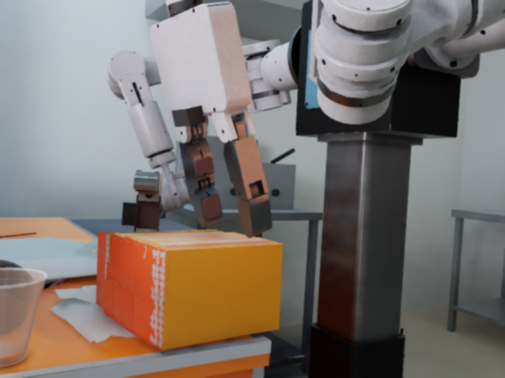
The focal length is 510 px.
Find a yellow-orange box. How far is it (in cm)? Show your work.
Pixel: (214, 298)
Edge pixels: (214, 239), (224, 338)
Apparent size = sqrt((224 - 214)^2 + (338 - 239)^2) = 100 px
Physical size: about 12.4 cm
Depth = focal length * physical size / apparent size = 510 * 12.4 / 100 = 63.2 cm
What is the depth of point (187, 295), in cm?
59.6
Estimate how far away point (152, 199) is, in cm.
89.5
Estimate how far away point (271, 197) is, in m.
2.62
